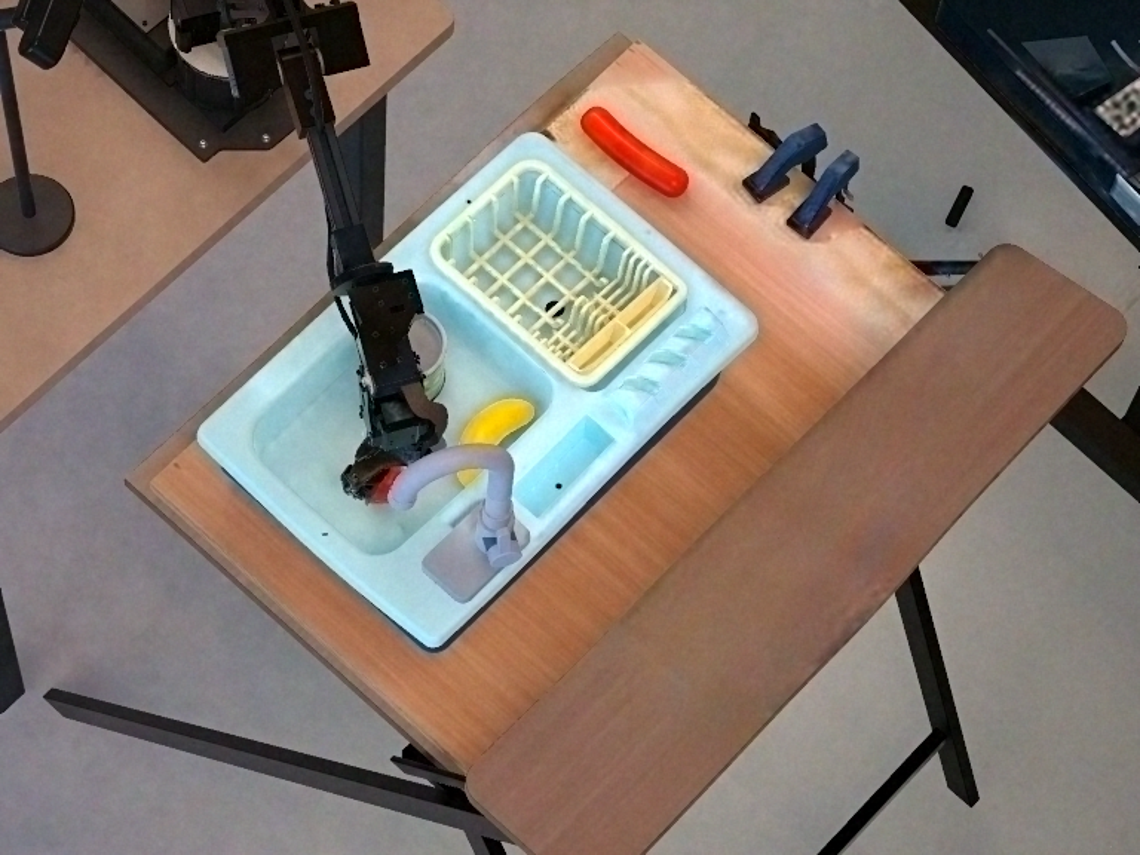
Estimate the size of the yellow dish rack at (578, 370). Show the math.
Actual span ≈ 18.1 cm
Edges: (474, 200), (639, 342)
Span in the image = sqrt((639 - 474)^2 + (342 - 200)^2) = 218 px
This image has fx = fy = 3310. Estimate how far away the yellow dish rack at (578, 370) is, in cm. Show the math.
Distance from the camera = focal length * actual span / span in the image = 3310 * 18.1 / 218 = 274.8 cm
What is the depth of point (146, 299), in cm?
275.9
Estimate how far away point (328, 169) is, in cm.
247.8
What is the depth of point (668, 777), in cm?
247.4
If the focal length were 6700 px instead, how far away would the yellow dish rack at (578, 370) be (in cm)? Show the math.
Distance from the camera = focal length * actual span / span in the image = 6700 * 18.1 / 218 = 556.3 cm
